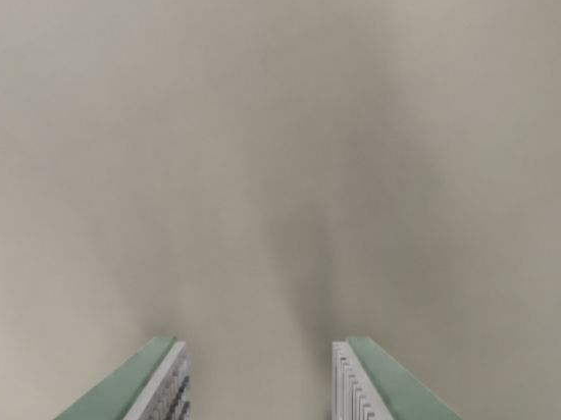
Operator: How far from the camera would you say the surface at (166, 392) is? [m] Leave out the unit.
Robot: 0.108
Operator: What's the camera depth reading for the surface at (526, 15)? [m] Leave out the unit.
Robot: 0.170
Operator: Checking: how far is the surface at (166, 392) from the surface at (182, 63)? [m] Leave out the unit.
Robot: 0.089
Operator: Estimate the distance between the camera and the surface at (476, 330). [m] Leave out the unit.
Robot: 0.172
Operator: Give me the range from the camera to the surface at (182, 63). [m] Leave out the unit.
Robot: 0.168
Operator: what's the real distance the surface at (476, 330) to the surface at (74, 90)
[m] Leave out the unit.
Robot: 0.118
Operator: Is the surface at (540, 32) nearer than 0.2 metres to the camera or not?
Robot: yes
